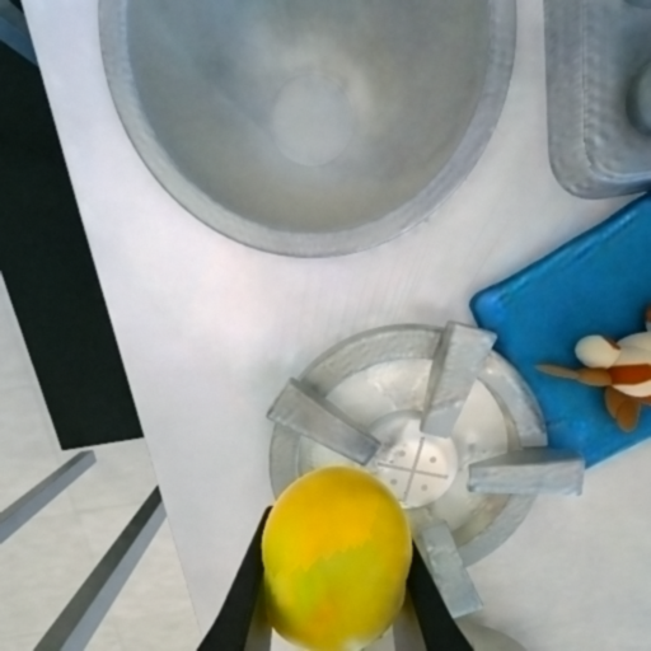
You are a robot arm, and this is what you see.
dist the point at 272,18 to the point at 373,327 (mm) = 168
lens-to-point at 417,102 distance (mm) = 162
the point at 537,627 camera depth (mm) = 177
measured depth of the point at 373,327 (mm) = 145
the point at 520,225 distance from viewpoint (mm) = 138
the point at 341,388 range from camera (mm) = 148
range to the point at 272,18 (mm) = 162
